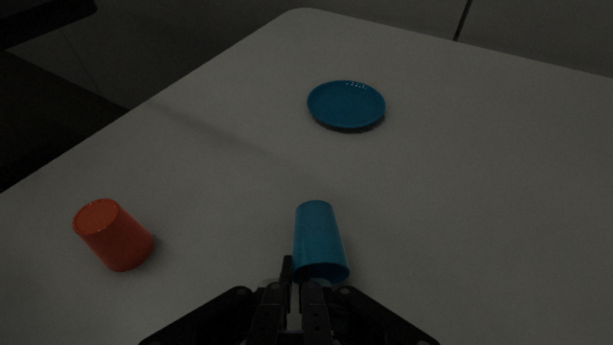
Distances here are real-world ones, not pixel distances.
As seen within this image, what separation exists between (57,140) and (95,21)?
567 millimetres

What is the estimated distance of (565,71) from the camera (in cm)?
44.3

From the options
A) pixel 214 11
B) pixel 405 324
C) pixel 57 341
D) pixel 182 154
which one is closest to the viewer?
pixel 405 324

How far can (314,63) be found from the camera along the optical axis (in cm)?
45.5

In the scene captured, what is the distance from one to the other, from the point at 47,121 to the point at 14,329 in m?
1.568

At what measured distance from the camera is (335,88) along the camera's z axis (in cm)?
40.3

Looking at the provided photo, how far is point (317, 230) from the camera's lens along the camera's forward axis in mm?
204

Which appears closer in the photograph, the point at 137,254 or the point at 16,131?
the point at 137,254

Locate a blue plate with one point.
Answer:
(355,96)

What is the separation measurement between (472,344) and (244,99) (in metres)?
0.350

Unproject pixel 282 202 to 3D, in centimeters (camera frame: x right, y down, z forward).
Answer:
(-2.4, 2.9, 28.6)

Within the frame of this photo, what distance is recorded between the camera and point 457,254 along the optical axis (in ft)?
0.827

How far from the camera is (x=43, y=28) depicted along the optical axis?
0.319 meters

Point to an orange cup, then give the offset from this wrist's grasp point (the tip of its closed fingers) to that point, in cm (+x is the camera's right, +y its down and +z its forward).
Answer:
(133,243), offset (-12.8, -1.3, 1.8)

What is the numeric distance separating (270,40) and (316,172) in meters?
0.304

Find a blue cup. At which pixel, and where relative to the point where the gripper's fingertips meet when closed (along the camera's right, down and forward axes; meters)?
(313,243), offset (0.012, -0.021, -0.016)

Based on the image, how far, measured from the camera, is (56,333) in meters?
0.212

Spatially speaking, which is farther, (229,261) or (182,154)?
(182,154)

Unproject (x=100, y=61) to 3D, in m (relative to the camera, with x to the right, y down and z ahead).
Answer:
(-0.872, -0.468, 1.251)

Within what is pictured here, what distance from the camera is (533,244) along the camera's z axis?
258 mm
